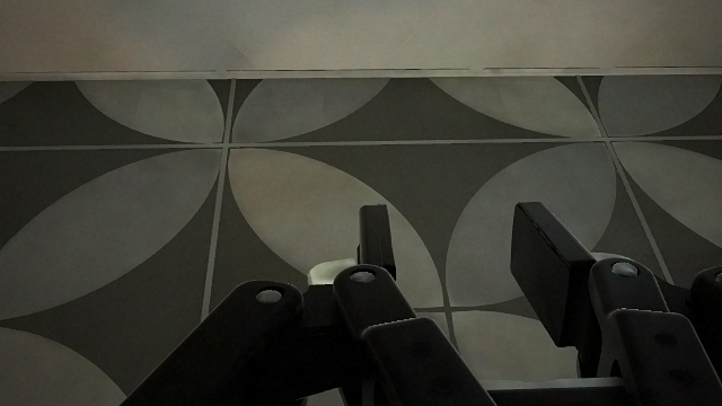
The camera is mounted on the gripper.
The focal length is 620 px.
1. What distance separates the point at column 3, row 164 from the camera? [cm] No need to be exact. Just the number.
34
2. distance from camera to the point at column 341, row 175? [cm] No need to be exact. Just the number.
34
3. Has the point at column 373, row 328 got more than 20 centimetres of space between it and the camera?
No.
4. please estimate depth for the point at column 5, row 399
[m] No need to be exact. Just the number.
0.26
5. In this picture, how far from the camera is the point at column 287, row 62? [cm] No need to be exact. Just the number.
39
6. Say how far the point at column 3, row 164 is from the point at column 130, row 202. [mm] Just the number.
80
